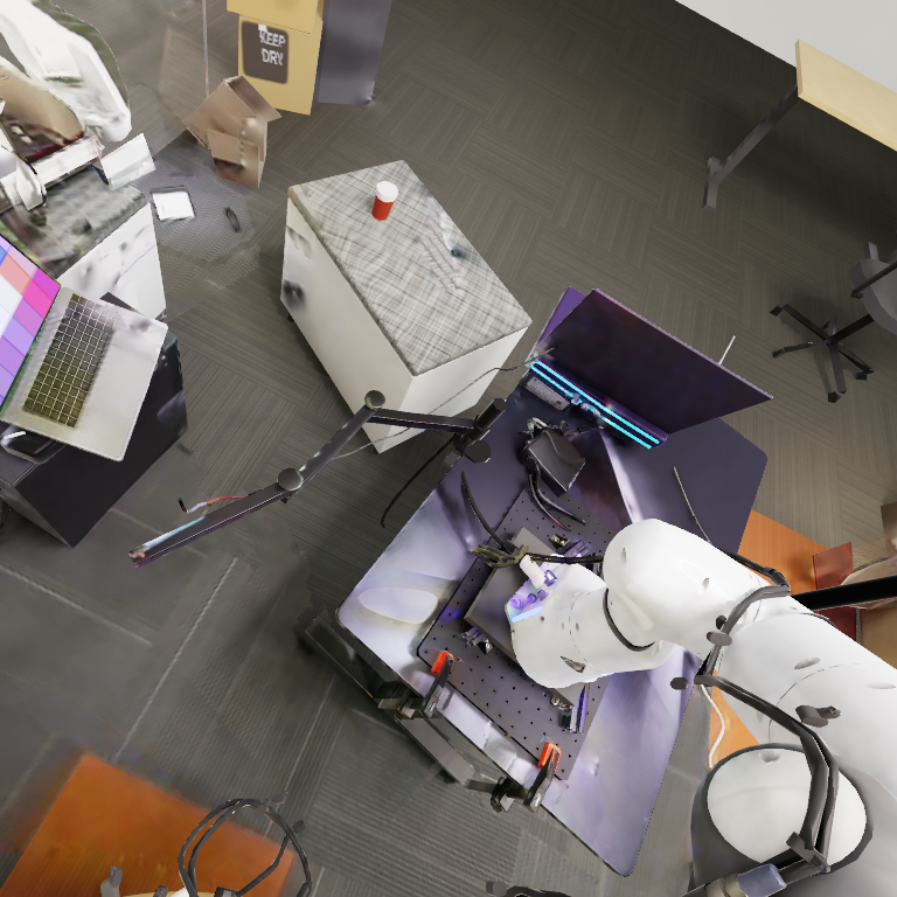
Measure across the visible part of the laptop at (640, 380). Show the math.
Physical size ~ 38.4 cm
Endpoints: (546, 322), (707, 421)
Apparent size = sqrt((707 - 546)**2 + (421 - 322)**2) = 189 px
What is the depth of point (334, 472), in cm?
182.6
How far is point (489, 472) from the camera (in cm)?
102.5
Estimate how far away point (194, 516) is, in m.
1.63
